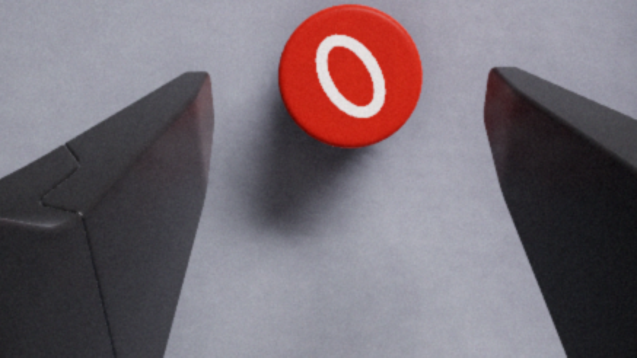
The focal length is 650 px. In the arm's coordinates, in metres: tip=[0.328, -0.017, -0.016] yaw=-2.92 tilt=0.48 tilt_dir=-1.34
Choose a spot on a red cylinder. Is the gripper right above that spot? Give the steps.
Red cylinder: at (366, 96)
Where the gripper would land: (344, 97)
Error right in the picture ≈ 0.004 m
Error up in the picture ≈ 0.000 m
Picture right, in the arm's axes = (cos(yaw), sin(yaw)) = (cos(-2.92), sin(-2.92)) = (-0.976, -0.220)
Picture up, in the arm's axes = (-sin(yaw), cos(yaw)) = (0.220, -0.976)
Move = error right × picture right + error up × picture up = 0.004 × (-0.976, -0.220) + 0.000 × (0.220, -0.976) = (-0.004, -0.001) m
Goal = tip + move = (0.328, -0.017) + (-0.004, -0.001) = (0.324, -0.018) m
Length of the move = √((-0.004)² + (-0.001)²) = 0.004 m
Lined up (within 0.02 m)? 0.004 < 0.02, so yes
